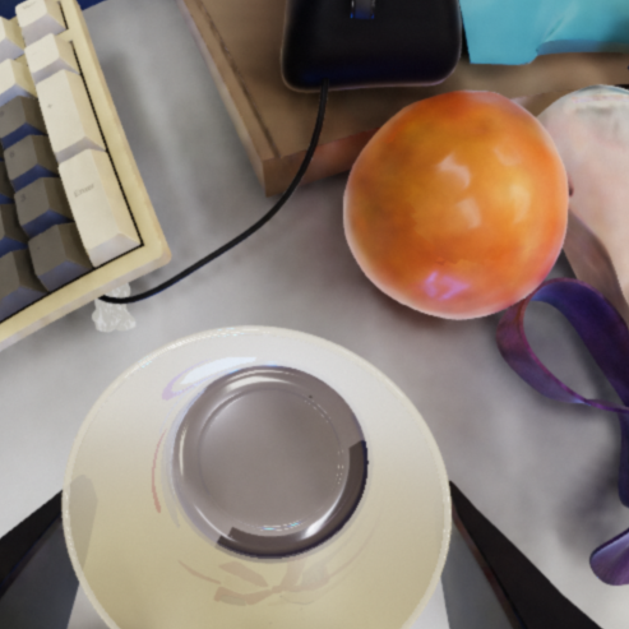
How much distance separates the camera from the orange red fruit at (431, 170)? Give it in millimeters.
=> 107
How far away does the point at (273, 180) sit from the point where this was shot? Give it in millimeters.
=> 166
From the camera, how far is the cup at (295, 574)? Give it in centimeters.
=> 12.9
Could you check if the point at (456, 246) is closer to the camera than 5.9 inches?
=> Yes
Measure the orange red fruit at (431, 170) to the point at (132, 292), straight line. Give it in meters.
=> 0.124
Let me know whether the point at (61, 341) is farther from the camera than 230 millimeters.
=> No
